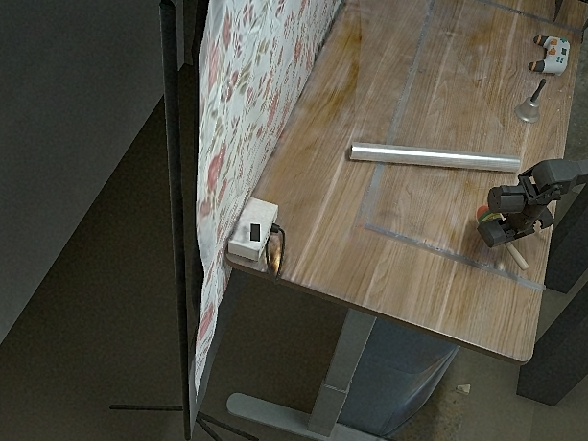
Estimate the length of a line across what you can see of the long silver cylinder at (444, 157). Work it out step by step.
True span ≈ 45.1 cm
Endpoints: (350, 150), (519, 164)
Span in pixels = √((519 − 350)² + (164 − 150)²) = 170 px
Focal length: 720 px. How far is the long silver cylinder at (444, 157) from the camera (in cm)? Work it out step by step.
Distance = focal length × true span ÷ span in pixels = 720 × 45.1 ÷ 170 = 191.0 cm
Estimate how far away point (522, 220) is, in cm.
159.4
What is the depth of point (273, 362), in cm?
246.1
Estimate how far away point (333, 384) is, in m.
2.010
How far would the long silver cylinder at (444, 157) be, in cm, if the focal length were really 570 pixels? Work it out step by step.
Distance = focal length × true span ÷ span in pixels = 570 × 45.1 ÷ 170 = 151.2 cm
